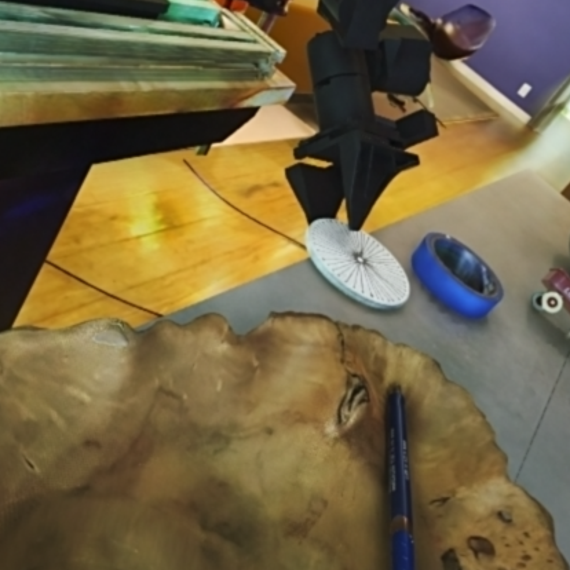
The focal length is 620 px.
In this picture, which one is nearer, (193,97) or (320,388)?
(320,388)

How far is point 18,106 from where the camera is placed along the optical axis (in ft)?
1.40

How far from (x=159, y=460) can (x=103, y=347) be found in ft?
0.18

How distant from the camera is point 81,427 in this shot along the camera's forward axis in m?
0.27

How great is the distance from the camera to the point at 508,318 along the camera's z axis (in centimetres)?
62.1

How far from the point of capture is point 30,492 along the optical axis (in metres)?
0.25

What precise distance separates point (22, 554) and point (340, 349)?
18.2 centimetres

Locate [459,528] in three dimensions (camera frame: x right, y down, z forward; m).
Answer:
(0.090, 0.123, 0.327)

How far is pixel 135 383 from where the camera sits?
289 mm

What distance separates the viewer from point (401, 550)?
29.7 cm

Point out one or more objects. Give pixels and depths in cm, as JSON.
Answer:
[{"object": "white round coaster", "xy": [375, 273], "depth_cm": 52.5}, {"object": "red wagon", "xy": [555, 299], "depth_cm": 62.9}, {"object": "blue tape roll", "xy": [424, 266], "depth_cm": 57.1}]

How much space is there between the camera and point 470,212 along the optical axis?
797mm

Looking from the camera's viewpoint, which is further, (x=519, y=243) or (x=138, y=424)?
(x=519, y=243)

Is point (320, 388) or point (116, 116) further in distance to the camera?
point (116, 116)

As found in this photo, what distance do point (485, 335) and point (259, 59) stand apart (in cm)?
36.1

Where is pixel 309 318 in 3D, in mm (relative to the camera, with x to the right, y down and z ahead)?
(15, 19, 363)

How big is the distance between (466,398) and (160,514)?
194 mm

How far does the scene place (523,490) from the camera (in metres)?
0.34
